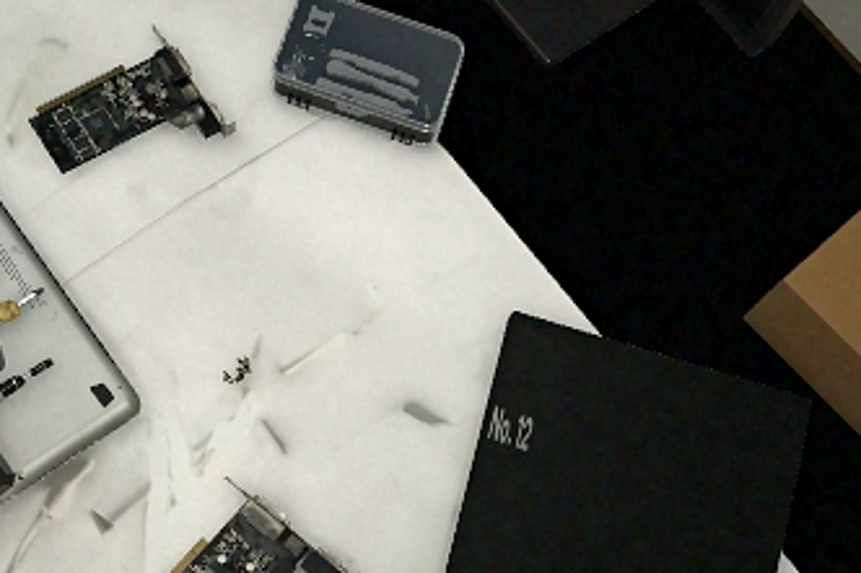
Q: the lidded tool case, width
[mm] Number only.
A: 105
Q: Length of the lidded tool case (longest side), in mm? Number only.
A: 159
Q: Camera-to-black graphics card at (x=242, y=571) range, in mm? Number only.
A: 993
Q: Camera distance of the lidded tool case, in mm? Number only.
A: 1106
